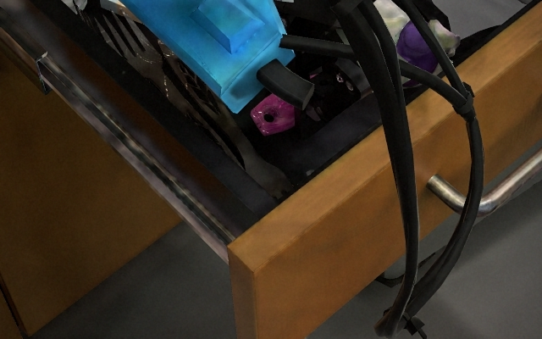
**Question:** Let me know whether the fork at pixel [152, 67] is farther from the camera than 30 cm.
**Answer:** yes

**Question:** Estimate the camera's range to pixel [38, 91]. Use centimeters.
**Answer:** approx. 100.8 cm

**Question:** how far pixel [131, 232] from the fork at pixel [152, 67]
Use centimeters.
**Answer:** approx. 62.5 cm

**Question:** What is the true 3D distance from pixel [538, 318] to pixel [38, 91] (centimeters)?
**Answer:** approx. 70.1 cm

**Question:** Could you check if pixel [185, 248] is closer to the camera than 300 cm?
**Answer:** yes

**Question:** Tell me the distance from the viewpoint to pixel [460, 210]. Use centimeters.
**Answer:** approx. 58.6 cm

